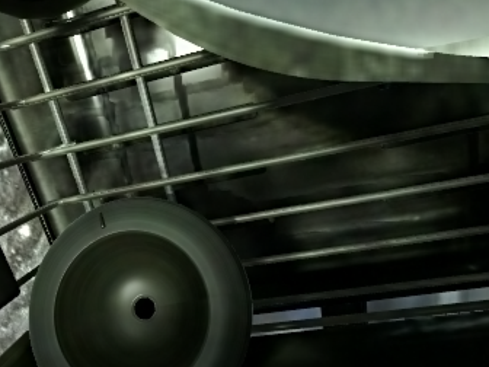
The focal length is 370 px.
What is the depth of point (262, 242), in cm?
22.5
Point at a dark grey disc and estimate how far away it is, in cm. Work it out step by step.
Position in the image: (118, 354)
Endpoints: (29, 316), (252, 316)
Size in the image = 252 - 29 = 223 px
Physical size ≈ 8.6 cm
Depth = focal length × physical size / size in the image = 370 × 8.6 / 223 = 14.3 cm
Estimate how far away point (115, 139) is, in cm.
15.9
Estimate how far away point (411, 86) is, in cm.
18.3
